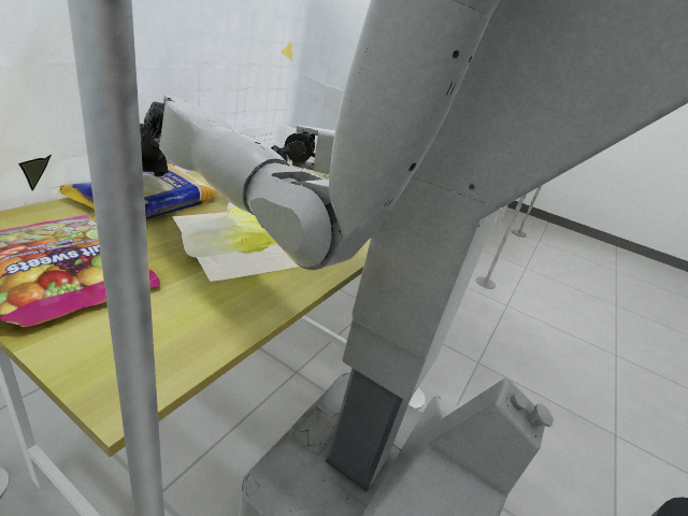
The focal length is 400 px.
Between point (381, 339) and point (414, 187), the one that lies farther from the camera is point (381, 339).
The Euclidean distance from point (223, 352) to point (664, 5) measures 64 centimeters.
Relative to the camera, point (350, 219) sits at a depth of 47 centimeters.
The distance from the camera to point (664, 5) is 39 centimeters.
